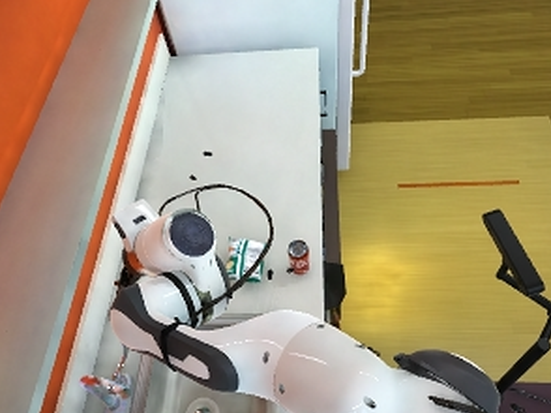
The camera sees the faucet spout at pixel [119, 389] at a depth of 99cm.
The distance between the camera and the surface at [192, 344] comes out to 57cm.
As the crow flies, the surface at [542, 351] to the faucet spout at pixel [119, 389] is 84cm.
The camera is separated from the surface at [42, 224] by 89cm.
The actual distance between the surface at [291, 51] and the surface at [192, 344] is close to 158cm.
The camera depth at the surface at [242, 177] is 157cm.
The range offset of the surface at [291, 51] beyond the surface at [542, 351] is 108cm.
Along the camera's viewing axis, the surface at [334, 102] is 218cm out.
